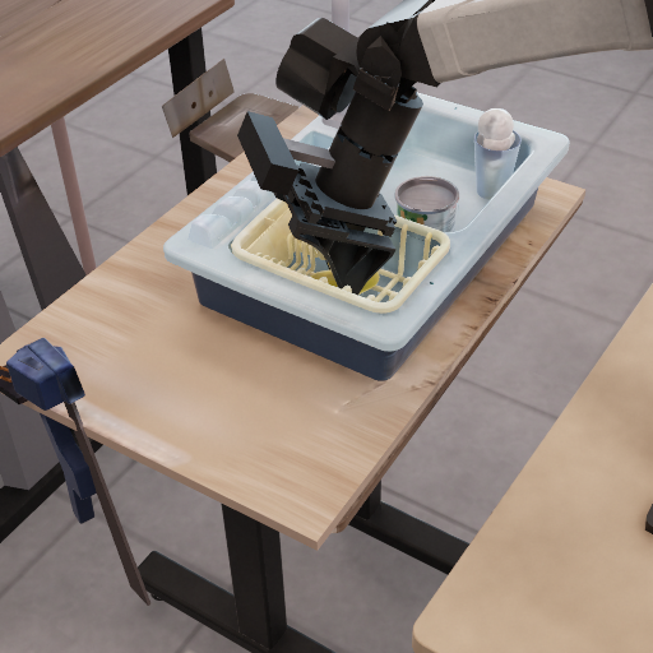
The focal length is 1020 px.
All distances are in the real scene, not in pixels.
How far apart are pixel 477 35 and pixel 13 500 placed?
49.28 inches

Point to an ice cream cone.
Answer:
(492, 135)

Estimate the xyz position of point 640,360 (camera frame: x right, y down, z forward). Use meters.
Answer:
(0.315, 0.034, 1.023)

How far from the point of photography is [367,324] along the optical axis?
0.90 metres

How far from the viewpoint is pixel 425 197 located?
3.453ft

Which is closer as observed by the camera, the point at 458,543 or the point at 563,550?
the point at 563,550

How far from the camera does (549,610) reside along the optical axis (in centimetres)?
81.3

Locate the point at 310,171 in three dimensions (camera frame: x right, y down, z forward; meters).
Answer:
(-0.014, -0.140, 0.924)

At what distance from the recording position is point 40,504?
174.1 centimetres

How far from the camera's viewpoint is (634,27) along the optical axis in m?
0.68

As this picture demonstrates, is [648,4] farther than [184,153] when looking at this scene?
No

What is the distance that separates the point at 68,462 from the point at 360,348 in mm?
298

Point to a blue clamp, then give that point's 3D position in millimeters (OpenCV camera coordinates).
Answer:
[38, 378], at (-247, 44, 879)

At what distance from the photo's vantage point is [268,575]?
1353 mm

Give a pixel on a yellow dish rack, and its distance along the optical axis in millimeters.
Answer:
[256, 248], 986 millimeters

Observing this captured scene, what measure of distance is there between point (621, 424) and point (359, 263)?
0.29 meters

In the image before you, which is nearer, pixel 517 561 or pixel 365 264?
pixel 517 561

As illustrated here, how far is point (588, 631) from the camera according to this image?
0.80m

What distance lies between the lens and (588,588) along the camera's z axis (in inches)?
32.55

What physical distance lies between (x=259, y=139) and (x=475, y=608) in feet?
1.39
